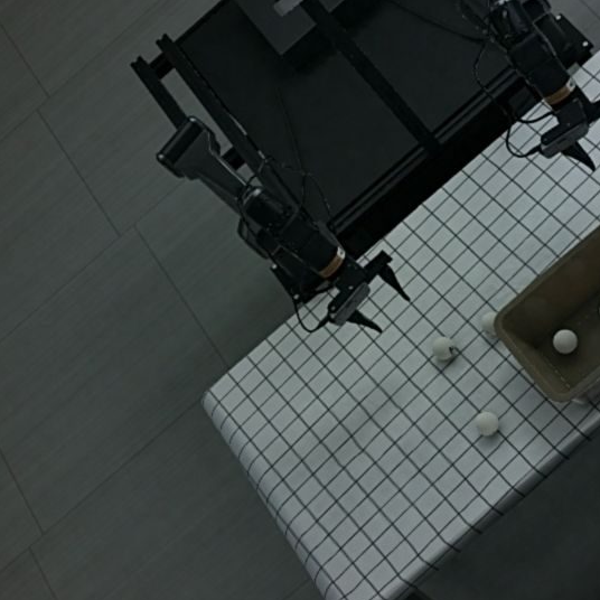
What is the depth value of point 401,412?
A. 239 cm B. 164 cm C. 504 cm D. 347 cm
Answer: D.
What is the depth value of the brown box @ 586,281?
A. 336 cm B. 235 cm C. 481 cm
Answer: A.
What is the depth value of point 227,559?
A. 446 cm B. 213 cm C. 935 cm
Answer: A.
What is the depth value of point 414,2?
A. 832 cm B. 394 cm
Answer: B.
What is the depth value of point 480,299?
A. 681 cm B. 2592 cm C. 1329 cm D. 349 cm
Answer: D.
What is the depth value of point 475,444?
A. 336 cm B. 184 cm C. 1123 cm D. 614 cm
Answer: A.
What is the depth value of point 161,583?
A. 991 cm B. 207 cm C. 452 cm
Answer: C.
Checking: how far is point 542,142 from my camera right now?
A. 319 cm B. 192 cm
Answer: A.
